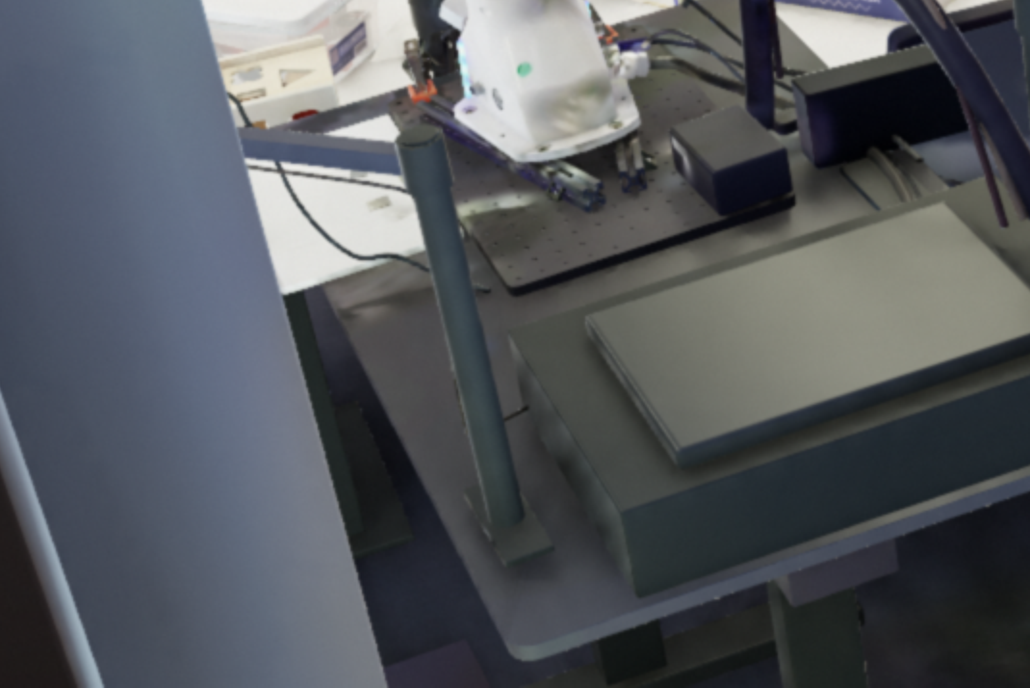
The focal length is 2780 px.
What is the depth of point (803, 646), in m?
2.445
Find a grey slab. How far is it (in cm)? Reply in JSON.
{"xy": [742, 392], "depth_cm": 229.2}
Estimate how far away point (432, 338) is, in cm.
265.6
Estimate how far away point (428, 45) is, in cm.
323.9
